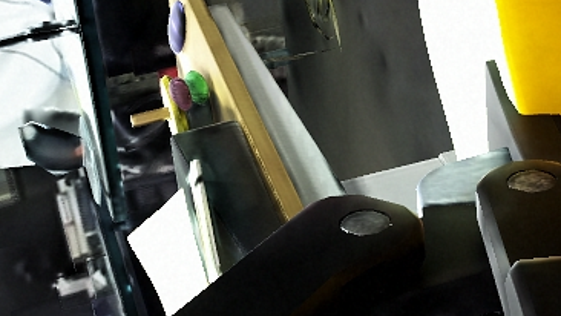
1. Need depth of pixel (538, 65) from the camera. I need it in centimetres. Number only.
14.8
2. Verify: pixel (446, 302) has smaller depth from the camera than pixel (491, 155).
yes
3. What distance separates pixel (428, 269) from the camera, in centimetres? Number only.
12.3
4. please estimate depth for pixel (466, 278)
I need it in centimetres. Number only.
12.1
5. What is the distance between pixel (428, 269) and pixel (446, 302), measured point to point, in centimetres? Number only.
0.4
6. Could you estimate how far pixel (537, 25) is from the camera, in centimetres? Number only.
15.0
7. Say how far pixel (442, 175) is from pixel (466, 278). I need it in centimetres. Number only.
2.3
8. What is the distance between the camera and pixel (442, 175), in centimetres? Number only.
14.2
